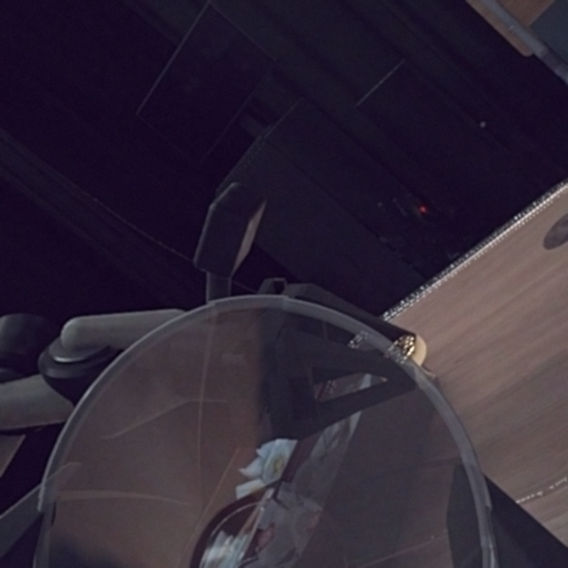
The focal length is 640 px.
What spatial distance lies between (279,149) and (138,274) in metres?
0.578

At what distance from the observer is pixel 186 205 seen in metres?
2.033

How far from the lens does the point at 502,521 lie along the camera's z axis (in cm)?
8.7

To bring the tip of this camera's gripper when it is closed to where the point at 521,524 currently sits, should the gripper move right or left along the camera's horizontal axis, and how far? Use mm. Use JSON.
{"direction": "right", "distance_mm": 34}

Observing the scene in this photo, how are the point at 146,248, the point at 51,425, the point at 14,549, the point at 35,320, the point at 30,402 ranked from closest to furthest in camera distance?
the point at 14,549 < the point at 30,402 < the point at 35,320 < the point at 51,425 < the point at 146,248

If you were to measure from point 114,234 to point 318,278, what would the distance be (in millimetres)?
661

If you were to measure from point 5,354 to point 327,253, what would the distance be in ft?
5.533

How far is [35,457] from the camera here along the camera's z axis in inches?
67.73

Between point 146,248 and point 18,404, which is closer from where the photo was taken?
point 18,404

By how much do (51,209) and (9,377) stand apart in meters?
1.640

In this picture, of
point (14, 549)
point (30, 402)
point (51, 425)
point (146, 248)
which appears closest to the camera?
point (14, 549)

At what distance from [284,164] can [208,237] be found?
162.2cm

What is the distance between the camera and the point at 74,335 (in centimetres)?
37.8

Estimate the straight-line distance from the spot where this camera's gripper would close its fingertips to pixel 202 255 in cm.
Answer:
25.0

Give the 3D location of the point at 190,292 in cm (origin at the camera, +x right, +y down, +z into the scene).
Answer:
(-29.5, 2.7, 200.1)

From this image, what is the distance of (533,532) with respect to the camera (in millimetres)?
84

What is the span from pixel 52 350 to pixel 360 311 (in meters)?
0.190

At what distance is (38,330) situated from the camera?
42.0 centimetres

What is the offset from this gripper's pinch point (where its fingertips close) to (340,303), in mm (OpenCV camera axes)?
(38, -23, 287)

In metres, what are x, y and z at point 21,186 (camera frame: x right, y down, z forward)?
(-0.784, -0.291, 1.901)

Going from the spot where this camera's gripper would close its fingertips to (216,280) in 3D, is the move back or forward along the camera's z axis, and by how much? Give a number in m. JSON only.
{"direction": "forward", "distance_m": 0.263}

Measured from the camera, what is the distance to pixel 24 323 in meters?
0.421

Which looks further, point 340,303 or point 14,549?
point 340,303

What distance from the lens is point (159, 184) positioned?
2.020 m

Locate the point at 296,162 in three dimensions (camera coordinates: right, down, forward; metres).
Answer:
(0.039, -0.371, 1.946)

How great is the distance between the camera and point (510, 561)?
3.25 inches

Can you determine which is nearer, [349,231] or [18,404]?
[18,404]
